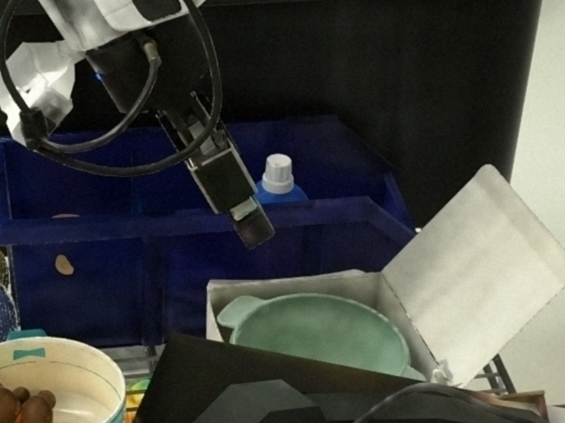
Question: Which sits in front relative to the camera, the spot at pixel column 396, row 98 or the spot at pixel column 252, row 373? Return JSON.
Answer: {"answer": "spot at pixel column 252, row 373"}

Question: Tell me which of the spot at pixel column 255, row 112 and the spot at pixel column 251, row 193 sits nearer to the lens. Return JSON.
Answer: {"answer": "spot at pixel column 251, row 193"}

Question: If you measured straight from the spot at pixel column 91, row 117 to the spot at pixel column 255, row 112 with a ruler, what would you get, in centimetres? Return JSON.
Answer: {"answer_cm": 13}

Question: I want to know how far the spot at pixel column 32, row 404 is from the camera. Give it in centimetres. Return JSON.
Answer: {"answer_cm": 143}

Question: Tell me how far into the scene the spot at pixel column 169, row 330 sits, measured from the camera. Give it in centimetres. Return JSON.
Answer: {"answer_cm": 154}

